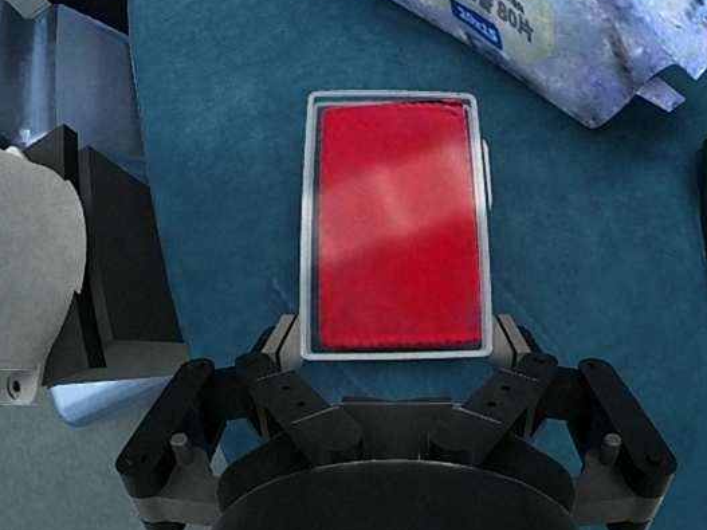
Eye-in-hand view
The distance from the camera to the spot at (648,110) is 9.0 inches.
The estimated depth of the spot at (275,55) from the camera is 10.2 inches.
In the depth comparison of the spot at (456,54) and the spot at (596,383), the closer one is the spot at (596,383).
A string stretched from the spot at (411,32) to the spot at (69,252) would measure 9.9 inches.
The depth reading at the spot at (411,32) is 9.9 inches.
